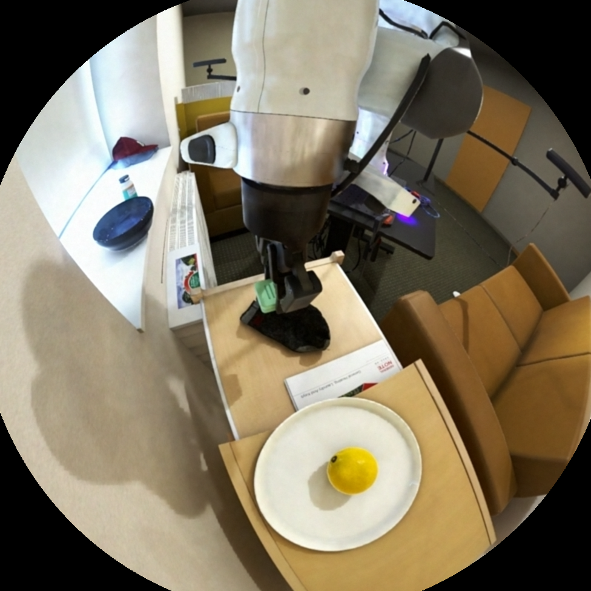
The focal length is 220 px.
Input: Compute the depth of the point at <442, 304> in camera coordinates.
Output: about 0.819 m
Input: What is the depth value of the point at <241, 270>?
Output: about 1.412 m
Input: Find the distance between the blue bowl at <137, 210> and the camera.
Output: about 0.476 m
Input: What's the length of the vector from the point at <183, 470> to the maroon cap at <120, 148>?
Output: about 1.358 m
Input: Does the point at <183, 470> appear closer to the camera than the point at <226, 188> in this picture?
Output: yes
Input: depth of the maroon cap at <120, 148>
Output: about 0.689 m
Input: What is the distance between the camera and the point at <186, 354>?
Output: about 0.583 m
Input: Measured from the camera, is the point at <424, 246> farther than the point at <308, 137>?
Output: yes
